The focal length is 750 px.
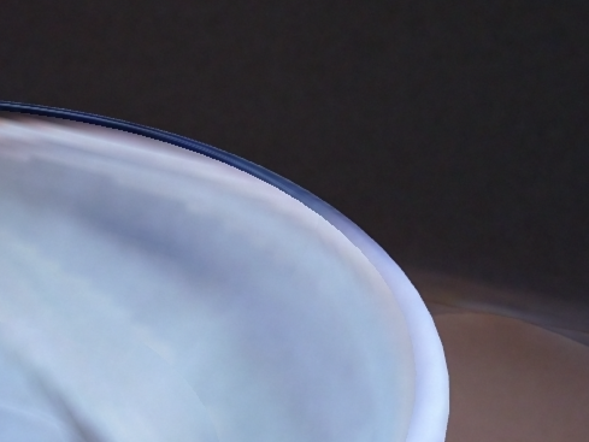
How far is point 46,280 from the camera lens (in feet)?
0.431

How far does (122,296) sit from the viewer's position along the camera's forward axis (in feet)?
0.425

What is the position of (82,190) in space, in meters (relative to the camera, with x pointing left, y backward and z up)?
(0.039, -0.135, 0.006)

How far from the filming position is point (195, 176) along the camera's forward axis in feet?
0.426

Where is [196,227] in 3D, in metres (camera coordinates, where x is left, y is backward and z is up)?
(0.017, -0.129, -0.001)

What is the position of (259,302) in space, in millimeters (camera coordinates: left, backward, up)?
(6, -118, -13)

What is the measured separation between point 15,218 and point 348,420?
0.076 m

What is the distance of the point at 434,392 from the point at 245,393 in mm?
41

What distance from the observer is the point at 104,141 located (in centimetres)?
13.4

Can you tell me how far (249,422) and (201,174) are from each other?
0.044 m

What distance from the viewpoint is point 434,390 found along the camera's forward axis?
75 millimetres

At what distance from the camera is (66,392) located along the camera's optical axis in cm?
12.3

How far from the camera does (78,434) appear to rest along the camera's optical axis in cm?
11.9

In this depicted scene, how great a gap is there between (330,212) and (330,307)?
0.048 ft

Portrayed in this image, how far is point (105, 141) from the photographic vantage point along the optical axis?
0.134m

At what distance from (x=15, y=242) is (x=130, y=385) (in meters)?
0.036

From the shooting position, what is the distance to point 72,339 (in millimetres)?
127

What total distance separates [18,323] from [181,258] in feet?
0.103
